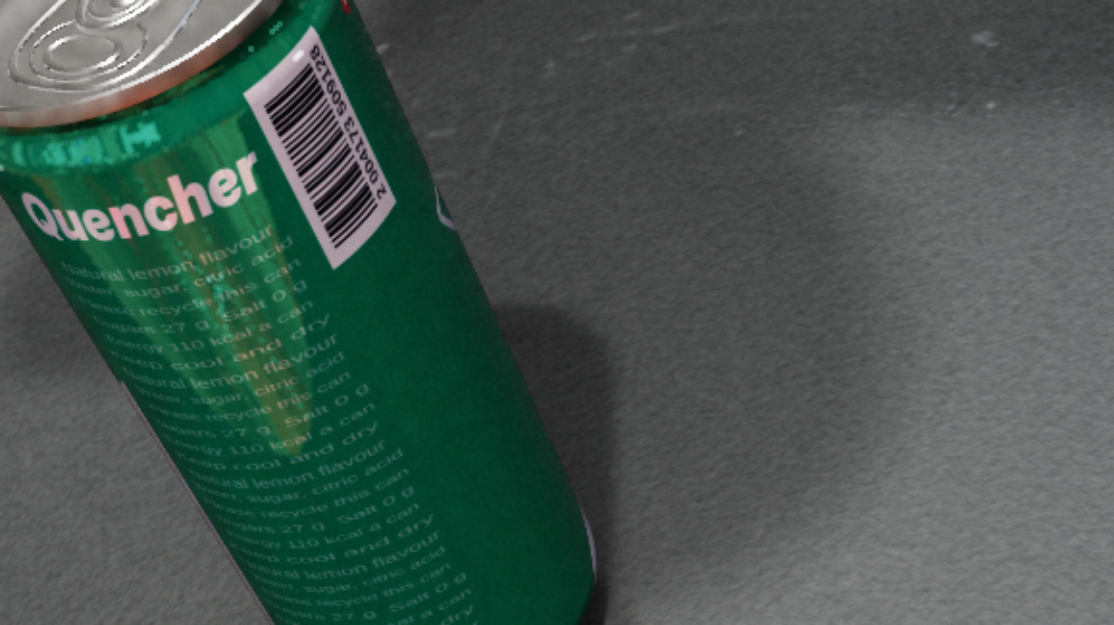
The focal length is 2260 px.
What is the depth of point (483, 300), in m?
0.324
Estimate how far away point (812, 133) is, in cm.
43.1
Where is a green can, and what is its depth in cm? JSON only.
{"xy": [152, 108], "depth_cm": 26.8}
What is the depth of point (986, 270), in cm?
39.1
